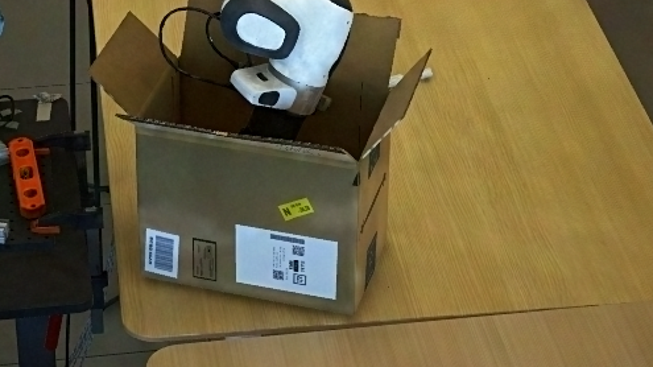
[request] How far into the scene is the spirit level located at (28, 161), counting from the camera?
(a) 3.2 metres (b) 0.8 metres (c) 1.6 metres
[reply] a
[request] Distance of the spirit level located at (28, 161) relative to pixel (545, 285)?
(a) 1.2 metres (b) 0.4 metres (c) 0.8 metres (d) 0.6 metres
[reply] c
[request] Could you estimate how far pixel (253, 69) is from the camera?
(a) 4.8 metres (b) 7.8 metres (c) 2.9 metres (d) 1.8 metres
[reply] c
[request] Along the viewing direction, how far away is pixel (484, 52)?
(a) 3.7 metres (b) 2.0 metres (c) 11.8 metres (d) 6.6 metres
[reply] a
